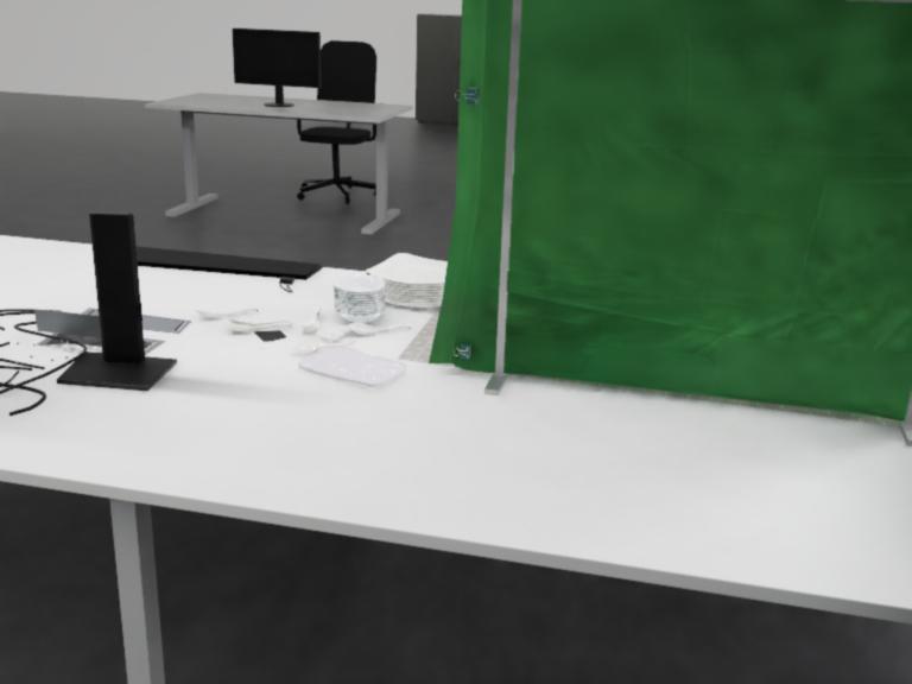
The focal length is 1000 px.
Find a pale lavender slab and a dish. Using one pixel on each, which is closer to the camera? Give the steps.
Pale lavender slab: pixel (337, 362), depth ~ 221.5 cm
Dish: pixel (347, 284), depth ~ 255.5 cm
Compare the depths: 221.5 < 255.5
Closer: pale lavender slab
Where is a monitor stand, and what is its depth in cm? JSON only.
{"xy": [125, 312], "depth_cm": 214.0}
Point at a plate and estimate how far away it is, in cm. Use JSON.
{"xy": [434, 271], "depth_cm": 274.9}
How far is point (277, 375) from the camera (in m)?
2.169
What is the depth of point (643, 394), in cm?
213.1
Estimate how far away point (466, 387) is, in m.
2.138
